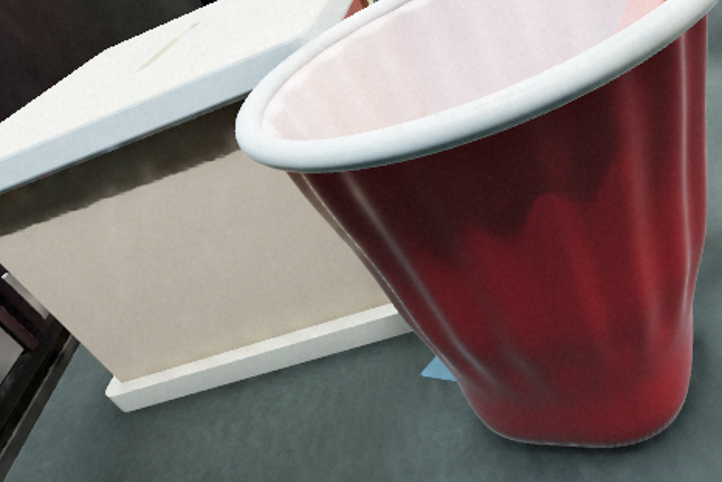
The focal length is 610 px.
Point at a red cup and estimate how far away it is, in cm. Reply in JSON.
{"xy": [473, 130], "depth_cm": 8.6}
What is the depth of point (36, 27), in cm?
42.9
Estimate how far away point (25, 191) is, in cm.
20.0
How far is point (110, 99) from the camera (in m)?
0.19
